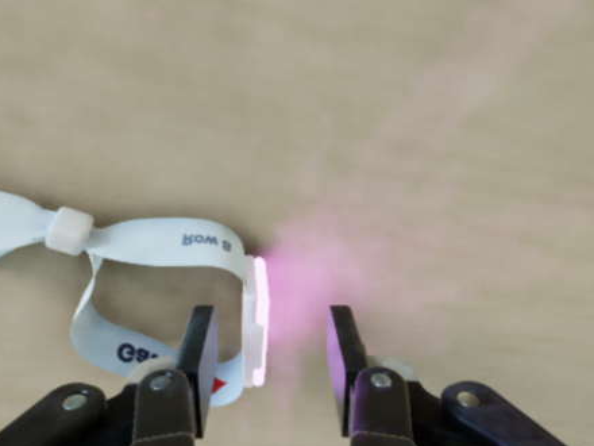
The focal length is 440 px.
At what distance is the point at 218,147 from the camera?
0.417 ft

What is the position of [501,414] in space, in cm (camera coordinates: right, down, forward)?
(4.3, 4.0, 9.6)

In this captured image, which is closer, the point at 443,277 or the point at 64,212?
the point at 64,212

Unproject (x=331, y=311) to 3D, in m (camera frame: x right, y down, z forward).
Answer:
(0.011, 0.028, 0.141)

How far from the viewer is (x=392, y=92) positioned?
124 millimetres

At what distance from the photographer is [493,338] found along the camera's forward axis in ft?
0.61

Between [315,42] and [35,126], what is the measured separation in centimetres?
8.0

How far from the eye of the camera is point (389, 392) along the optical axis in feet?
0.33

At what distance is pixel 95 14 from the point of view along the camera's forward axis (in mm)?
104

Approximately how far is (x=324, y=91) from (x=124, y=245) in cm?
7.2

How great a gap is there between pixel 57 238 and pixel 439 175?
0.12m

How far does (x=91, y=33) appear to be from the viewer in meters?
0.11

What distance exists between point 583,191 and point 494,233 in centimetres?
3.1

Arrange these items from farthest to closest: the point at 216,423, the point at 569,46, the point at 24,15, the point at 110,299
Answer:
the point at 216,423 → the point at 110,299 → the point at 569,46 → the point at 24,15

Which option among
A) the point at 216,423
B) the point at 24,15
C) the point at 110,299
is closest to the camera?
the point at 24,15

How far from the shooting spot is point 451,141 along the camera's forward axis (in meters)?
0.14

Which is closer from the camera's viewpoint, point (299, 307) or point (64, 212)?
point (64, 212)

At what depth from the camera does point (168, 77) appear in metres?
0.12

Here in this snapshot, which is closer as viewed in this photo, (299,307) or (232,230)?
(232,230)

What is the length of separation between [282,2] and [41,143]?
0.254 ft

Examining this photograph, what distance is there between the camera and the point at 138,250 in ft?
0.40

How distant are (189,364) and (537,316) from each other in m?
0.14

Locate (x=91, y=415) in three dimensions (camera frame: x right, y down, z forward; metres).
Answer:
(-0.044, 0.041, 0.093)
